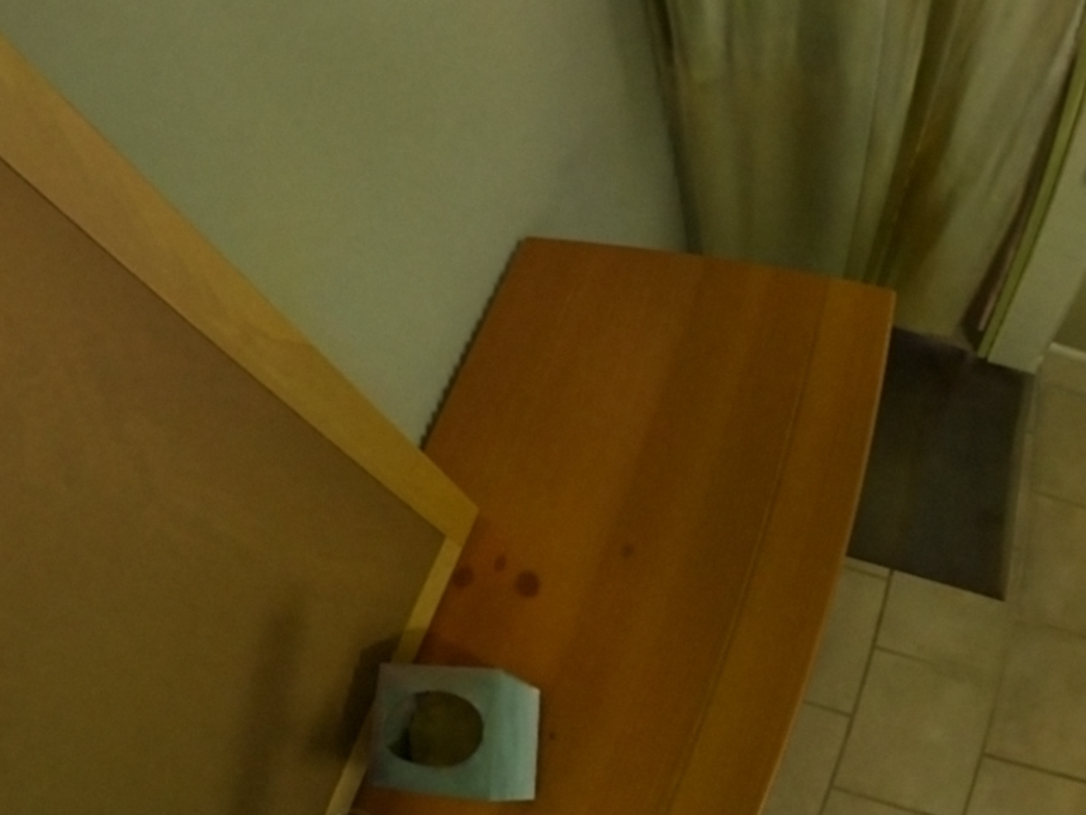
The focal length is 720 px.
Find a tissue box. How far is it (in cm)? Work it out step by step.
Location: (448, 705)
Endpoints: (449, 796), (457, 667)
Size in pixels = sqrt((457 - 449)^2 + (796 - 667)^2) = 129 px
Real size: about 11.0 cm
Distance = focal length * real size / size in pixels = 720 * 11.0 / 129 = 61.4 cm
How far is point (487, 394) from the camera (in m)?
0.863
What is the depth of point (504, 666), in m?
0.728
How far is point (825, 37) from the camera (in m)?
0.998
